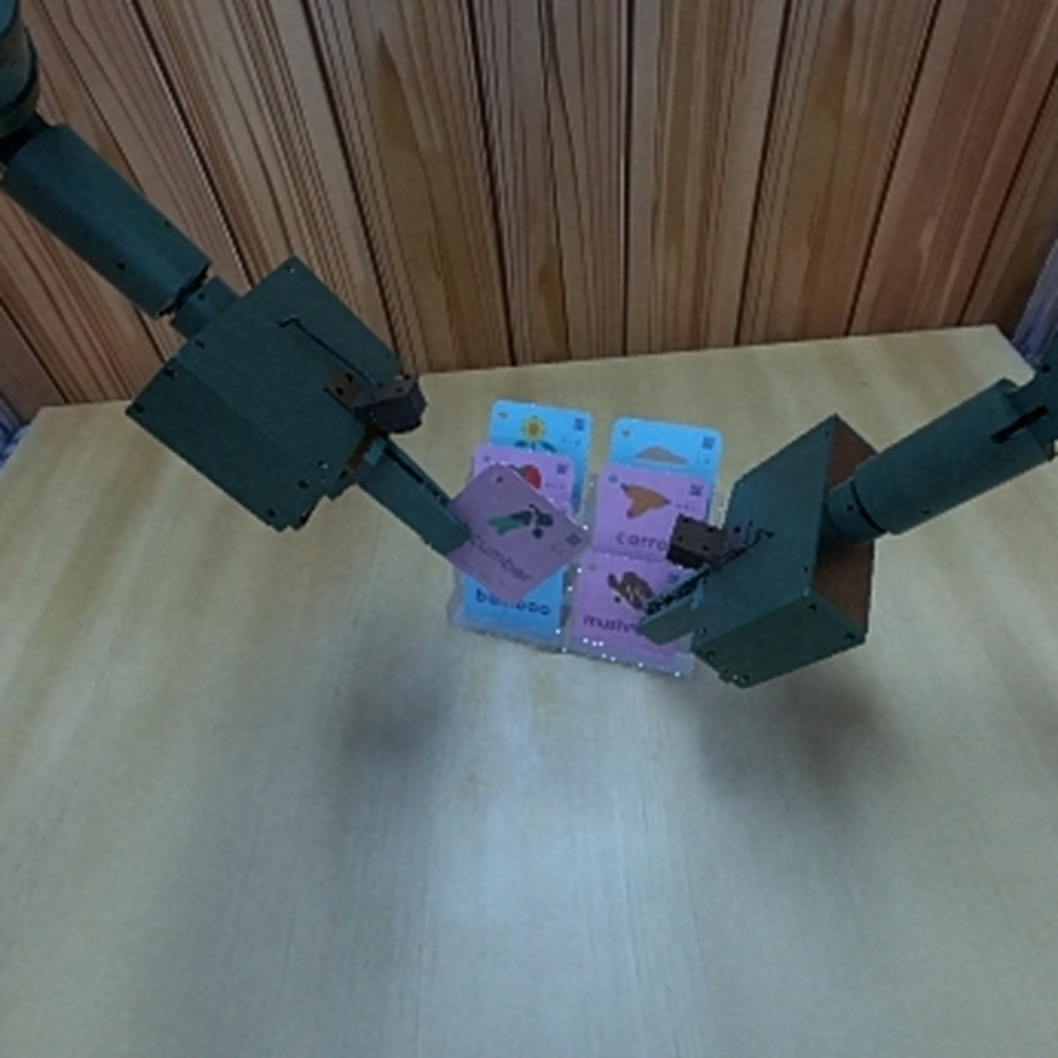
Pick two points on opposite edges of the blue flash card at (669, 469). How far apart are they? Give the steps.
Physical span ~ 8.0 cm
Edges: (609, 459), (715, 477)
Span in the image = sqrt((715 - 609)**2 + (477 - 459)**2) = 108 px
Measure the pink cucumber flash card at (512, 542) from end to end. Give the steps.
Physical span ~ 7.8 cm
Edges: (456, 495), (551, 574)
Span in the image = sqrt((551 - 456)**2 + (574 - 495)**2) = 124 px
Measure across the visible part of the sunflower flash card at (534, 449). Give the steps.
Physical span ~ 7.8 cm
Edges: (489, 443), (586, 457)
Span in the image = sqrt((586 - 489)**2 + (457 - 443)**2) = 98 px
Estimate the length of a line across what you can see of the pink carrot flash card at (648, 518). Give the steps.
Physical span ~ 6.8 cm
Edges: (642, 559), (656, 471)
Span in the image = sqrt((656 - 642)**2 + (559 - 471)**2) = 89 px
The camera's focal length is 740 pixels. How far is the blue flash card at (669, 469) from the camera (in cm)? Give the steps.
Distance from the camera = focal length * physical span / span in the image = 740 * 8.0 / 108 = 54.8 cm
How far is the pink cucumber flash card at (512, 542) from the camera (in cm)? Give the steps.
Distance from the camera = focal length * physical span / span in the image = 740 * 7.8 / 124 = 46.5 cm
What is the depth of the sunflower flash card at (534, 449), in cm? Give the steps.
Distance from the camera = focal length * physical span / span in the image = 740 * 7.8 / 98 = 58.9 cm
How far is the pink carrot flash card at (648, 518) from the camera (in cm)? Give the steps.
Distance from the camera = focal length * physical span / span in the image = 740 * 6.8 / 89 = 56.5 cm
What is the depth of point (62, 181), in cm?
33.3
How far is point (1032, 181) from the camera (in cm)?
74.4
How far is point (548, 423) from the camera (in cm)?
57.0
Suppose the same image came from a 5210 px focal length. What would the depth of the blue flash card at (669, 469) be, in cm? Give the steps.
Distance from the camera = focal length * physical span / span in the image = 5210 * 8.0 / 108 = 385.9 cm
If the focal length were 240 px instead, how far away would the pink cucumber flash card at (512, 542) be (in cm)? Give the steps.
Distance from the camera = focal length * physical span / span in the image = 240 * 7.8 / 124 = 15.1 cm
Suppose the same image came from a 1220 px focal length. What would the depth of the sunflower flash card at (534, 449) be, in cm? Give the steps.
Distance from the camera = focal length * physical span / span in the image = 1220 * 7.8 / 98 = 97.1 cm
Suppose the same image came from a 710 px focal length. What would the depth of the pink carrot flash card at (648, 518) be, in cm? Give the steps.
Distance from the camera = focal length * physical span / span in the image = 710 * 6.8 / 89 = 54.2 cm
